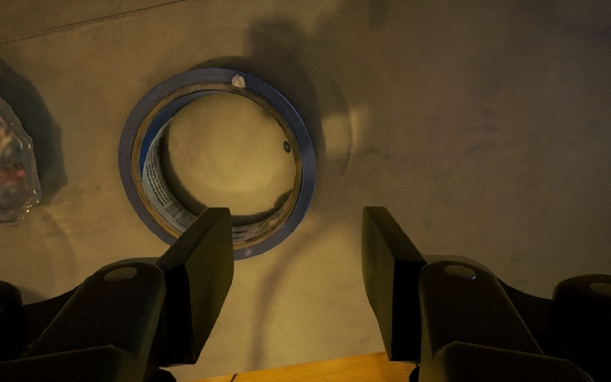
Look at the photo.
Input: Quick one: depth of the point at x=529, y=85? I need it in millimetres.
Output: around 174 millimetres
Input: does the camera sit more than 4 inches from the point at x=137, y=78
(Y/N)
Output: Y
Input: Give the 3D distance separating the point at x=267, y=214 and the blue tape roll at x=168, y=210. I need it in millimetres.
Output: around 53 millimetres
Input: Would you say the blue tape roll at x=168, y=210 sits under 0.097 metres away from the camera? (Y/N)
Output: N
